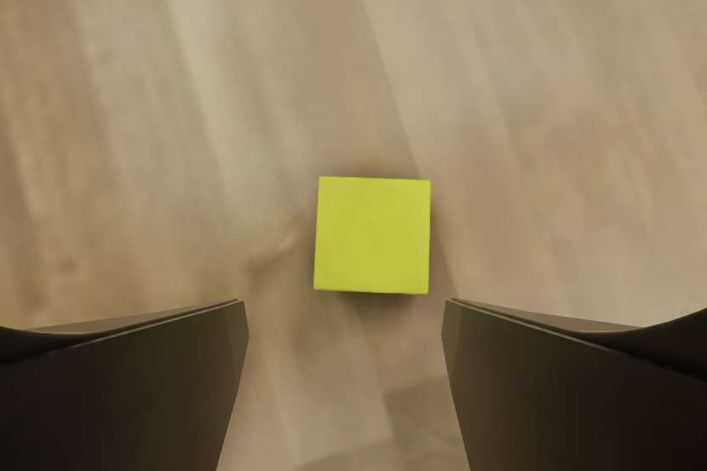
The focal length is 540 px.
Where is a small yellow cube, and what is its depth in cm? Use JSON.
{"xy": [363, 256], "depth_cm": 12.0}
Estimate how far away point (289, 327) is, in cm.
14.3
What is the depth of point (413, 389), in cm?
14.0
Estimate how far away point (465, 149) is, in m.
0.15
